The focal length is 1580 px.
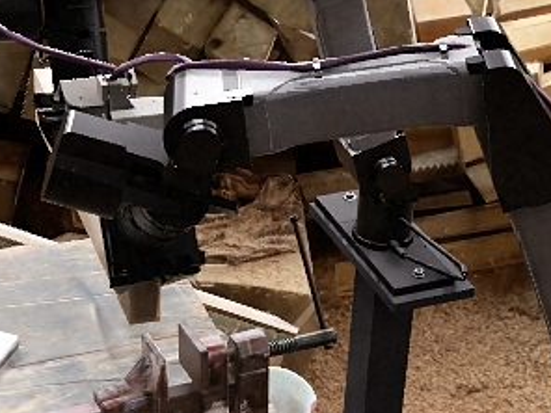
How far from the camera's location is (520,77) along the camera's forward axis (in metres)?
1.17

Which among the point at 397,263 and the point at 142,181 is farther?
the point at 397,263

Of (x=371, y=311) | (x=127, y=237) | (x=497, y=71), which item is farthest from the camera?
(x=371, y=311)

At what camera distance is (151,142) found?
1226 millimetres

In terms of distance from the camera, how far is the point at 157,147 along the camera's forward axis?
1.22 meters

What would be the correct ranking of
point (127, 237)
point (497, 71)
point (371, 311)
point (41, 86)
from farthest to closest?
1. point (371, 311)
2. point (41, 86)
3. point (127, 237)
4. point (497, 71)

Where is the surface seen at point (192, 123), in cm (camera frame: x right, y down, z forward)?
(-6.2, -6.1, 117.5)

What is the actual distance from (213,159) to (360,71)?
12.8cm

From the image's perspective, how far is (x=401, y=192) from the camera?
171.4 centimetres

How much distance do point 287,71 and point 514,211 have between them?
209mm

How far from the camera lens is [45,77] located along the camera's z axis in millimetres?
1692

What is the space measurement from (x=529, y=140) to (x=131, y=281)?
36.1 centimetres

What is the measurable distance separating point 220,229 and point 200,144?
114.5 cm

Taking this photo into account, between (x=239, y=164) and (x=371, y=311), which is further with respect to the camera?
(x=371, y=311)

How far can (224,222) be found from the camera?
91.45 inches

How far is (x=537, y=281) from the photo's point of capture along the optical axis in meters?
1.28

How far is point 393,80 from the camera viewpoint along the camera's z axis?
3.894ft

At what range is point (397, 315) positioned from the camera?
1816 millimetres

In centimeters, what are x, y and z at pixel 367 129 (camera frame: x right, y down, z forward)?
(7.0, -5.8, 120.6)

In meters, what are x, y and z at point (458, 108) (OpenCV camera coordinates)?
(0.137, -0.073, 1.194)

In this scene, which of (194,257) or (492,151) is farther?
(194,257)

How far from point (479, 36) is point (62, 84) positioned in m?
0.41

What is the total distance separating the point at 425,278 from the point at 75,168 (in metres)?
0.61
